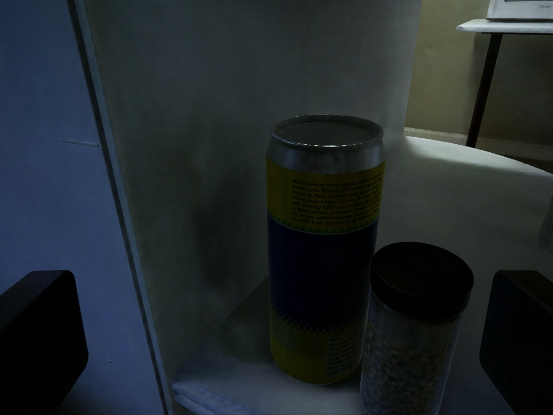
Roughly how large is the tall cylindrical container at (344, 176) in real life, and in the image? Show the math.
True size ~ 14.8 cm
Opposite edges: (325, 114), (325, 384)
Size in the image = 384 - 114 = 270 px
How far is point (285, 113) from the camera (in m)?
0.28
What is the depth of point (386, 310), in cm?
17.2
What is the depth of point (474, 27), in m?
1.46
